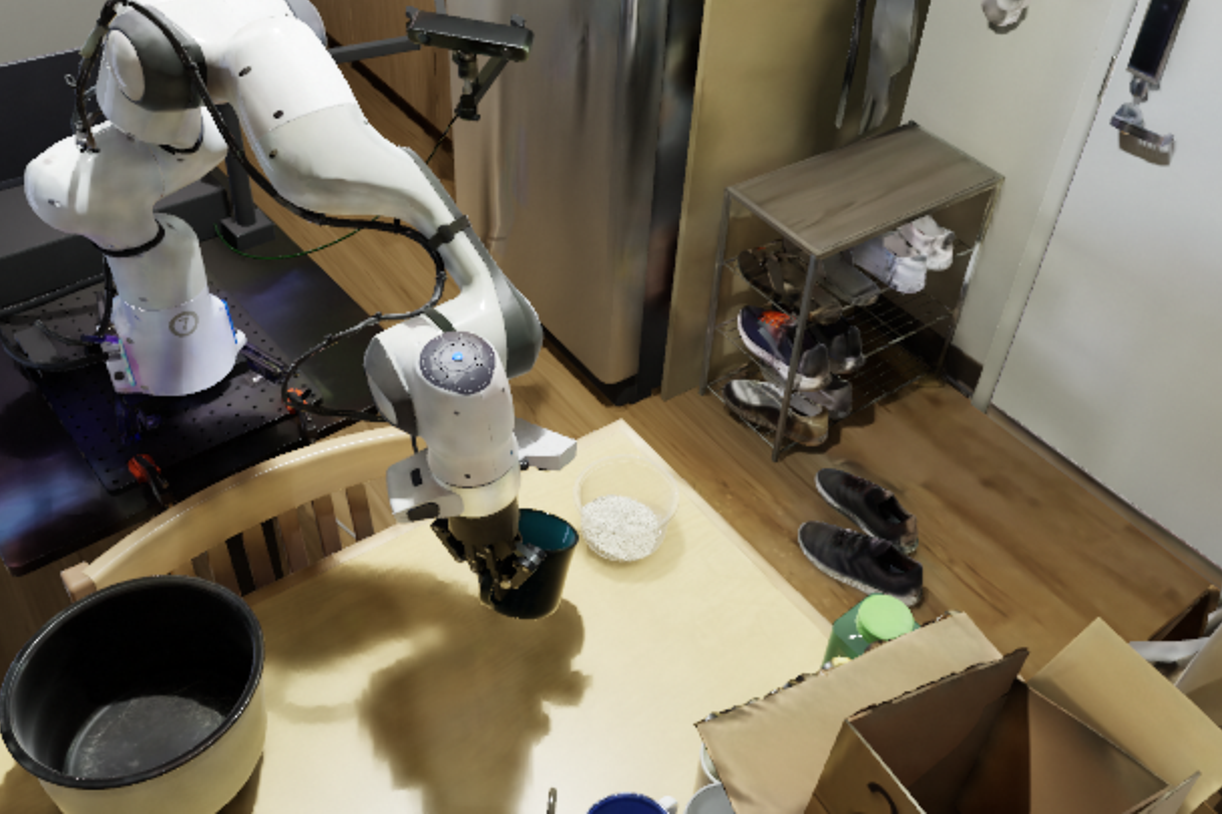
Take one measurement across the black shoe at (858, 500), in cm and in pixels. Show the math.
Physical span ~ 27.5 cm
Edges: (816, 477), (918, 534)
Span in the image = sqrt((918 - 816)**2 + (534 - 477)**2) = 117 px
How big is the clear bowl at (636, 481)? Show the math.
Physical span ~ 14.3 cm
Edges: (626, 454), (626, 560)
Span in the image = 560 - 454 = 106 px
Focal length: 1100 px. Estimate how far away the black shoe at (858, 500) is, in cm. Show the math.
Depth = focal length * physical span / span in the image = 1100 * 27.5 / 117 = 258.5 cm
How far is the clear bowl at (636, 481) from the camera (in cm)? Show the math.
Depth = focal length * physical span / span in the image = 1100 * 14.3 / 106 = 148.4 cm
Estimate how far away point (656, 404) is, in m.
2.816
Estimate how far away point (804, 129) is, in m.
2.568
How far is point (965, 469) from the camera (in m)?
2.741
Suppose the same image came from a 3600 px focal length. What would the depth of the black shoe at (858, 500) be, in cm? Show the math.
Depth = focal length * physical span / span in the image = 3600 * 27.5 / 117 = 846.2 cm
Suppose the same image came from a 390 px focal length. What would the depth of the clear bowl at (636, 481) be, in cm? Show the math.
Depth = focal length * physical span / span in the image = 390 * 14.3 / 106 = 52.6 cm
